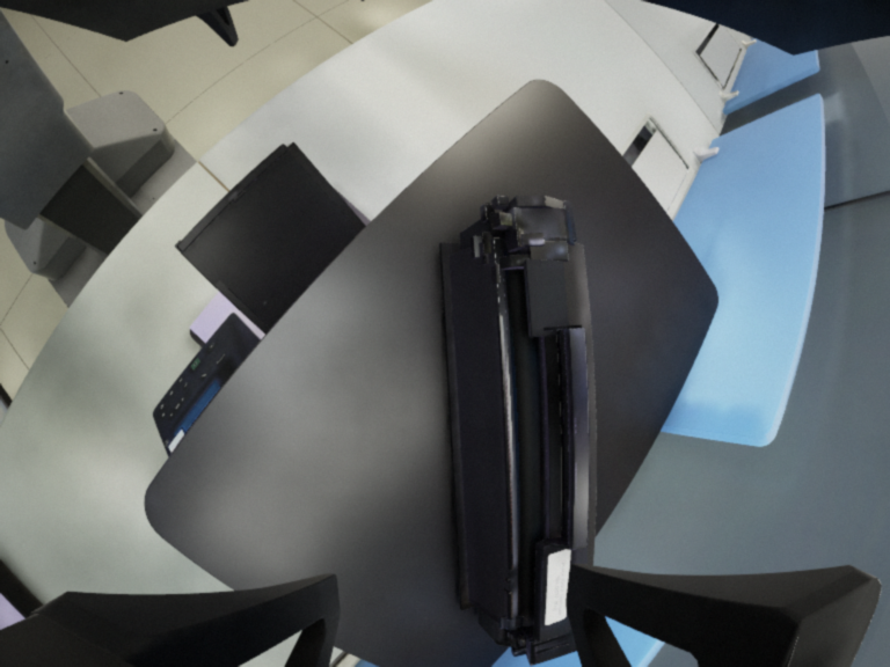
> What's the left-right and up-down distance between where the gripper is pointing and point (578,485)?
right 0.059 metres / up 0.005 metres
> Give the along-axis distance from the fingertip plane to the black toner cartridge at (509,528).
0.098 metres
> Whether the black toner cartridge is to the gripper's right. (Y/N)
Y
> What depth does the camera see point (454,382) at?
0.229 metres
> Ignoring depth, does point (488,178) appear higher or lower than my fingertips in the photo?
higher
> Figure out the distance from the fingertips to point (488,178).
0.234 metres
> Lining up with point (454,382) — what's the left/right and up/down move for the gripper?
right 0.003 metres / up 0.051 metres
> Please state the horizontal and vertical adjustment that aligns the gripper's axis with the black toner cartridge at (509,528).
right 0.030 metres / down 0.023 metres
